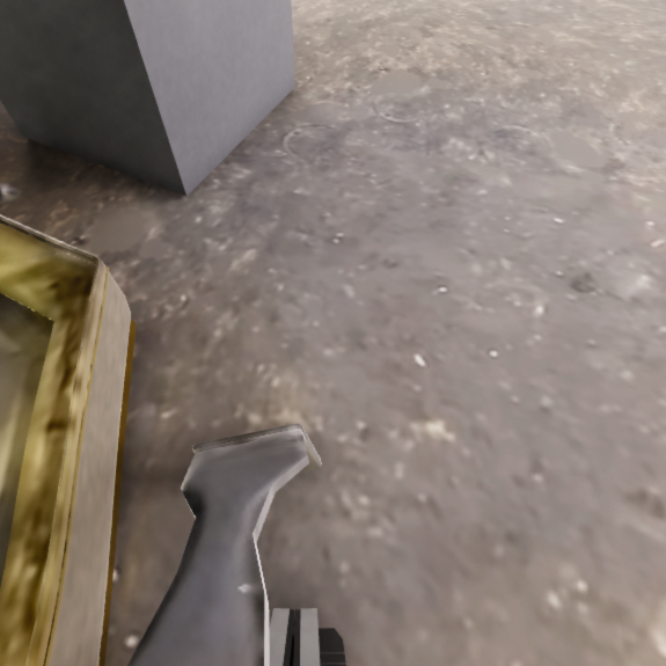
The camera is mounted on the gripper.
> need distance the dark grey handle seen at (231, 482) to the surface at (153, 294)
A. 5.2 inches
B. 11.3 inches
A
> Say whether the dark grey handle seen at (231, 482) is located less than 10 inches from the camera that shot this.
A. No
B. Yes
B
> What depth does the camera see the surface at (235, 351) at?
A. 30.1 inches
B. 15.5 inches
C. 8.0 inches
D. 58.6 inches
C
> Estimate, in the real 3D scene, the distance from the surface at (174, 16) to the surface at (202, 315).
A. 11.8 inches
B. 1.3 inches
C. 2.7 inches
D. 5.6 inches
D
> What is the true 3D distance from the surface at (235, 351) to the surface at (253, 307)?
1.0 inches
> Measure how far the surface at (614, 363) and the surface at (134, 35) are from each other.
A. 22.1 inches
B. 10.3 inches
C. 47.6 inches
D. 102.4 inches
B
> How far away does the surface at (174, 16) sit from the point where this was shot?
A. 3.6 inches
B. 7.8 inches
B
> How far is the surface at (134, 35) from me, looking through this camera?
A. 7.2 inches
B. 16.4 inches
C. 10.8 inches
A
